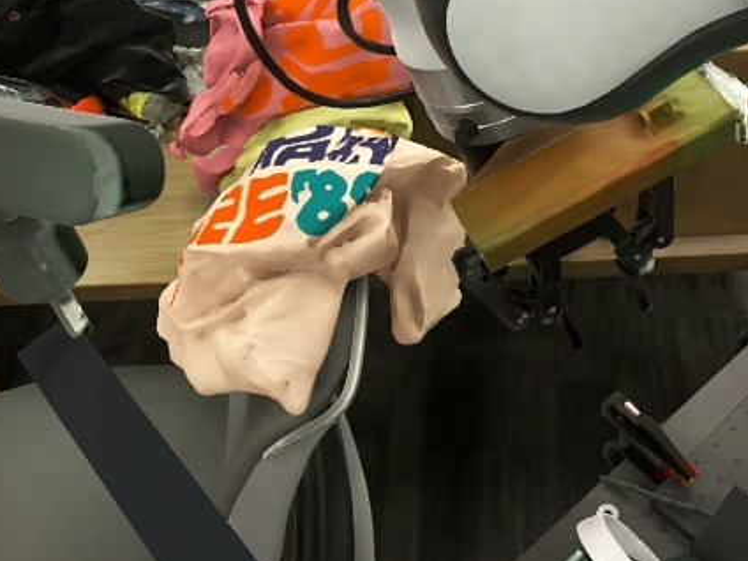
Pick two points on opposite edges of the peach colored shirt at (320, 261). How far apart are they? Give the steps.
True span ≈ 23.3 cm
Edges: (190, 380), (440, 153)
Span in pixels = √((440 − 190)² + (380 − 153)²) = 338 px
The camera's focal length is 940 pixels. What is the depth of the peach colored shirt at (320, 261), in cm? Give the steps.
Distance = focal length × true span / span in pixels = 940 × 23.3 / 338 = 64.8 cm
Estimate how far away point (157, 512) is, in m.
0.325
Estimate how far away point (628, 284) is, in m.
0.595
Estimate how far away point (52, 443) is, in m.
1.152
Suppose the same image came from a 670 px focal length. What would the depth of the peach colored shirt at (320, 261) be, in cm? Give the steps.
Distance = focal length × true span / span in pixels = 670 × 23.3 / 338 = 46.2 cm
